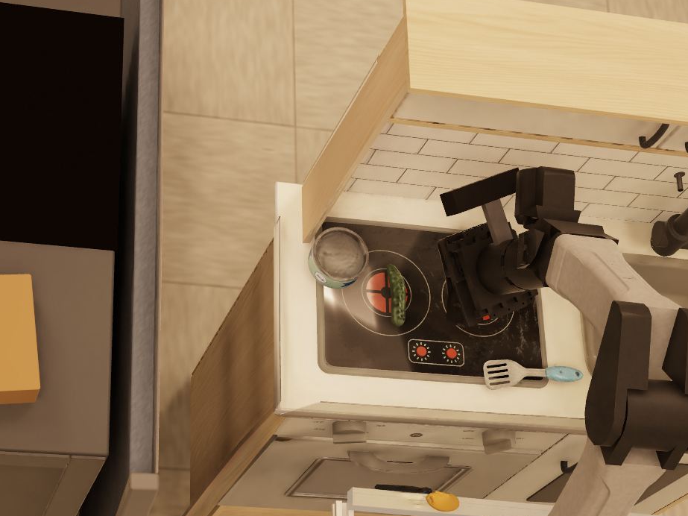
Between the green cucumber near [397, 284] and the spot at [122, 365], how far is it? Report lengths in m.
0.34 m
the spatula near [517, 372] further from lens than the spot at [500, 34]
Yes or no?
yes
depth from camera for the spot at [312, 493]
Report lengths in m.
2.16 m
